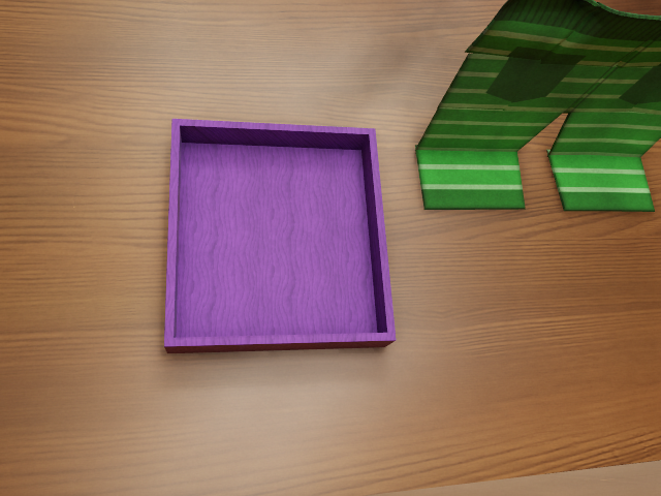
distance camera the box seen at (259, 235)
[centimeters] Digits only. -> 60
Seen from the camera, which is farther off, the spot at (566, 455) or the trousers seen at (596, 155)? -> trousers seen at (596, 155)
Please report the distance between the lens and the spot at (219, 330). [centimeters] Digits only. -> 56
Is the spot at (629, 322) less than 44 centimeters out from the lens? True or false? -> false
